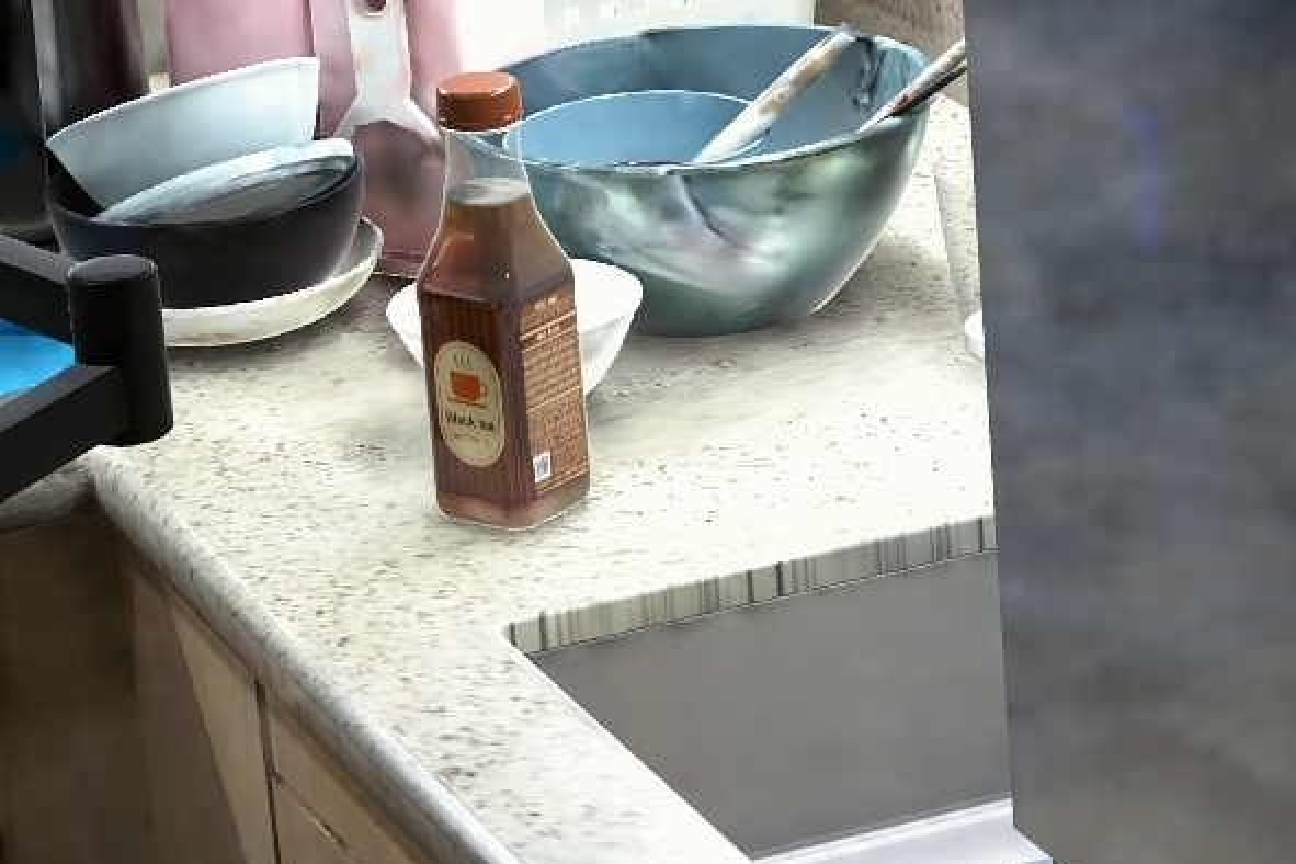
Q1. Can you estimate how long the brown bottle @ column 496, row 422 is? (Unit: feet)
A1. Roughly 0.6 ft at its longest.

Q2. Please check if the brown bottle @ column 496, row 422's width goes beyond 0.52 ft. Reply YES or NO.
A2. NO.

